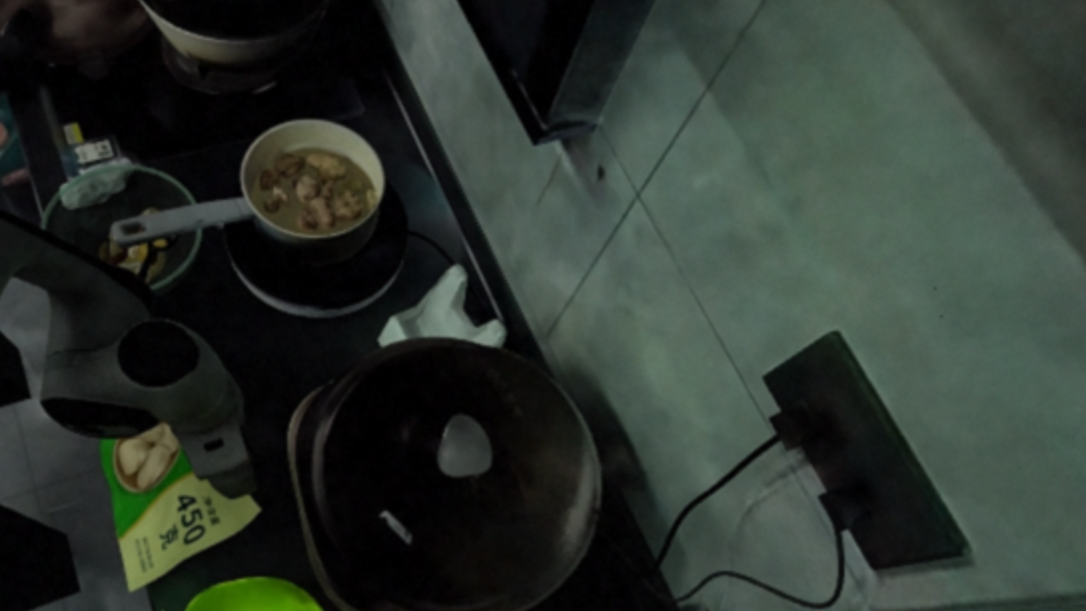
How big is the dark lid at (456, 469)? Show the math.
Real span ≈ 29.5 cm
Endpoints: (378, 363), (549, 594)
Span in pixels = √((549 − 378)² + (594 − 363)²) = 287 px
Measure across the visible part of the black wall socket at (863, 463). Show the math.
Real span ≈ 17.3 cm
Endpoints: (795, 353), (924, 562)
Span in pixels = √((924 − 795)² + (562 − 353)²) = 246 px
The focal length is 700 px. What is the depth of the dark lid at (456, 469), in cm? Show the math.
Distance from the camera = focal length × real span / span in pixels = 700 × 29.5 / 287 = 72.0 cm
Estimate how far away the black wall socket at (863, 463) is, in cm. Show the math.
Distance from the camera = focal length × real span / span in pixels = 700 × 17.3 / 246 = 49.2 cm
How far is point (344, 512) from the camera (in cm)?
69.5
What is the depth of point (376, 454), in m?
0.701
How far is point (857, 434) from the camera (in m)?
0.519
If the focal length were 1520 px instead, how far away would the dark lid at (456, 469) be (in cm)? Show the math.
Distance from the camera = focal length × real span / span in pixels = 1520 × 29.5 / 287 = 156.2 cm
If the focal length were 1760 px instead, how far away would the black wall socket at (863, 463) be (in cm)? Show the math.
Distance from the camera = focal length × real span / span in pixels = 1760 × 17.3 / 246 = 123.8 cm
